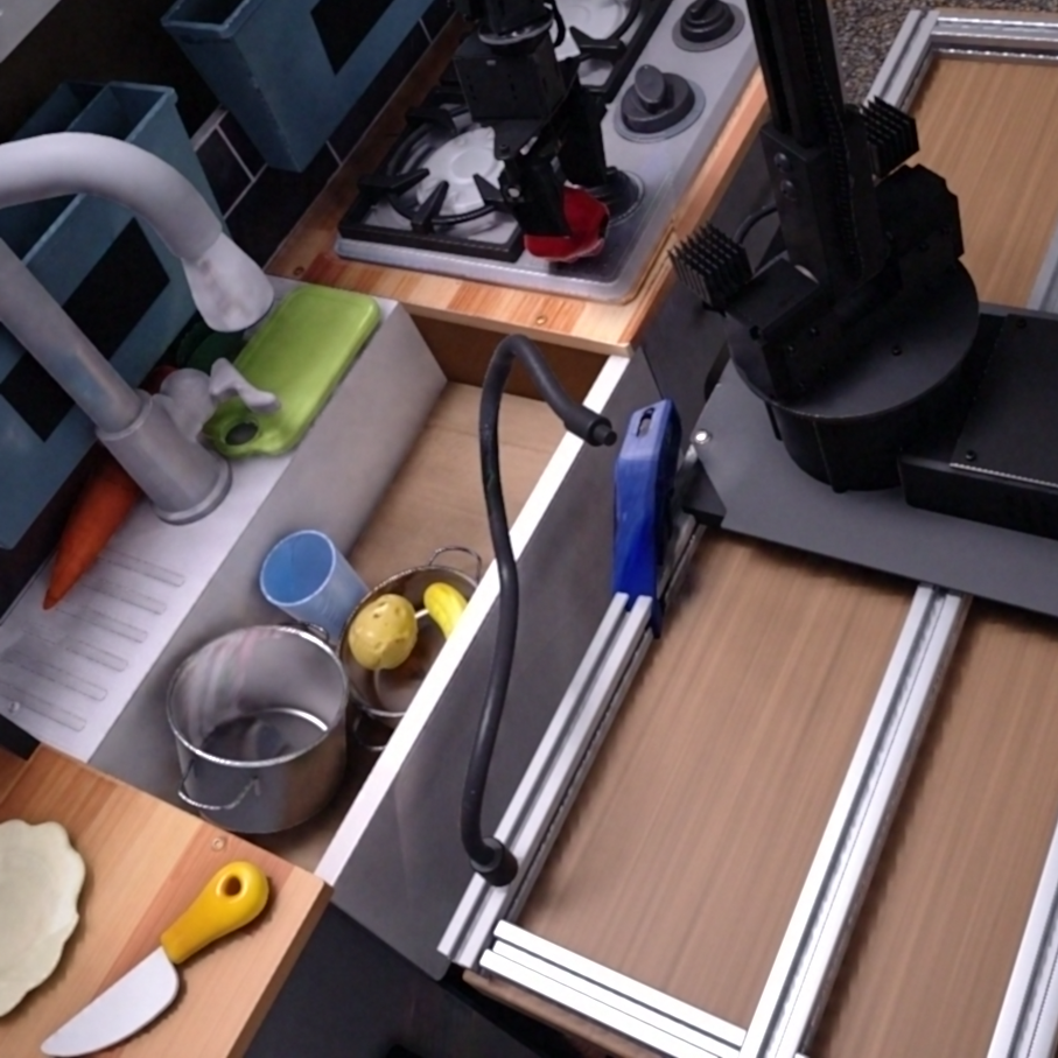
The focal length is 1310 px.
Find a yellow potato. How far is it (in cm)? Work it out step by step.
Position in the image: (376, 628)
Endpoints: (358, 660), (411, 607)
Span in the image = √((411 - 358)² + (660 - 607)²) = 75 px
Real span ≈ 4.1 cm
Distance = focal length · real span / span in the image = 1310 · 4.1 / 75 = 71.6 cm
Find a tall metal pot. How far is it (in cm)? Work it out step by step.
Position in the image: (259, 745)
Endpoints: (247, 626), (275, 831)
Span in the image = √((275 - 247)² + (831 - 626)²) = 207 px
Real span ≈ 11.0 cm
Distance = focal length · real span / span in the image = 1310 · 11.0 / 207 = 69.6 cm
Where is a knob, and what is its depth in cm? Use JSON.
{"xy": [657, 107], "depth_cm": 80.0}
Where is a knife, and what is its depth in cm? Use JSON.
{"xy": [233, 888], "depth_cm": 59.6}
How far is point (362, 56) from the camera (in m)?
0.852
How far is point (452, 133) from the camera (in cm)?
84.3
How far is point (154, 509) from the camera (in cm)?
75.4
